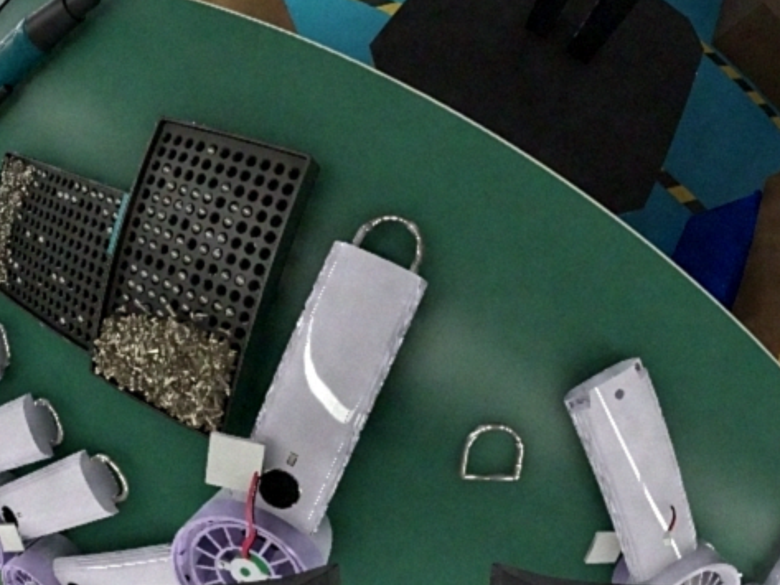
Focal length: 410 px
Query: In the left-right direction, how far is the fan seen at (x=300, y=453) from the fingers? [cm]
Result: 4.3 cm to the left
Query: For this image, determine the depth of the white fan cover shell seen at (x=627, y=419). [cm]
Result: 15.3 cm
Query: State the gripper-frame displacement from the fingertips to the black mesh tray seen at (x=173, y=249). [cm]
Result: 11.0 cm to the left / 11.7 cm up / 4.5 cm forward
Query: Are the gripper fingertips closer than 10 cm to the surface at (x=304, y=381)?
Result: yep
Query: how far is the hand from the surface at (x=441, y=429) at the finger tips
[cm]
Result: 8.2 cm
Query: Work out how far left or right the white fan cover shell seen at (x=627, y=419) is from the claw. [cm]
Result: 9.1 cm to the right
Query: Would lining up on the surface at (x=246, y=53) mean heading right?
Result: nope
